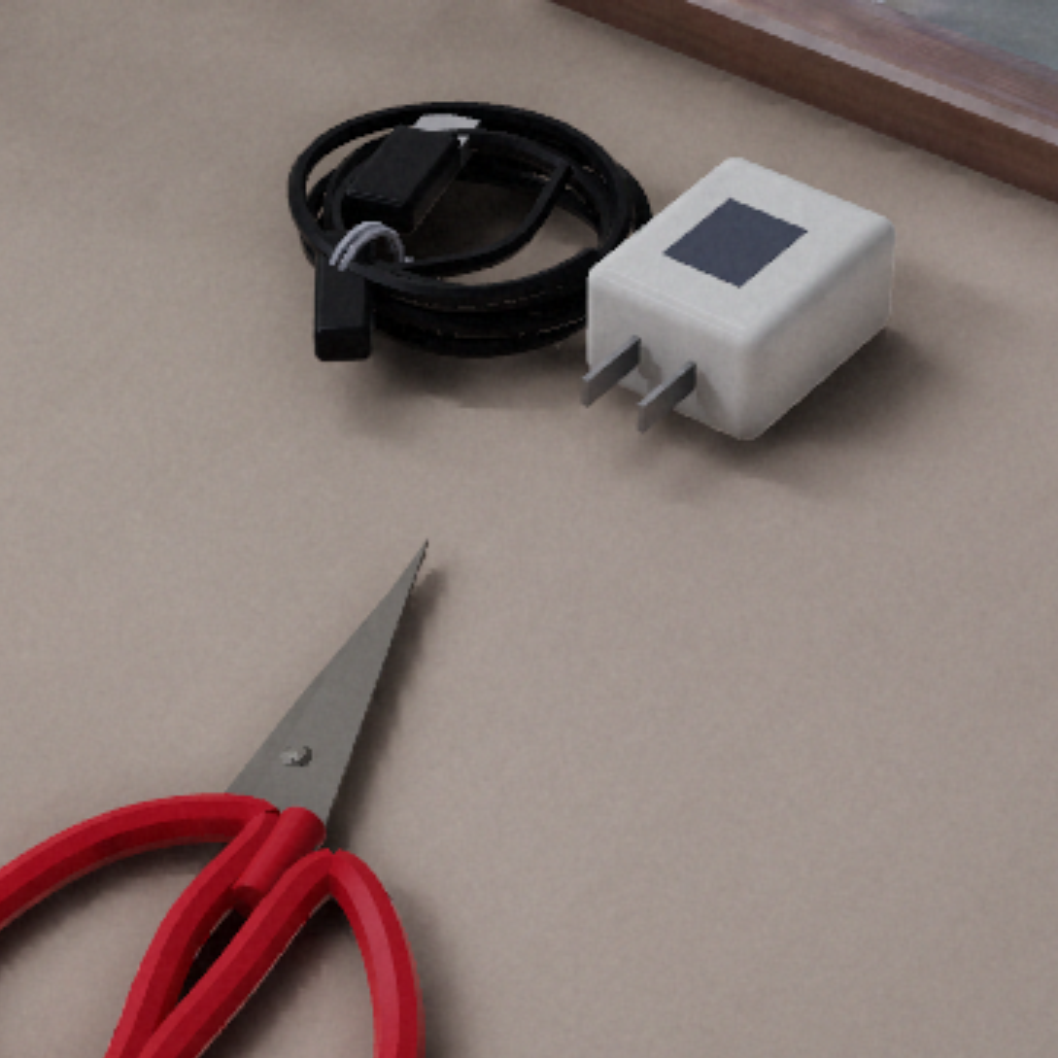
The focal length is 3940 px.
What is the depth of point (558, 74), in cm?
82.2
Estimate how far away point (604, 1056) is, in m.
0.626
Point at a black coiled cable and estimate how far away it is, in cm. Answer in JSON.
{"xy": [409, 173], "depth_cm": 77.1}
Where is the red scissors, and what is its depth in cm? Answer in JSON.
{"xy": [272, 835], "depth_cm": 65.6}
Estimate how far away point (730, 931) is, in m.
0.644
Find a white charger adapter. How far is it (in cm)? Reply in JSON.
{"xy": [709, 307], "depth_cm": 72.1}
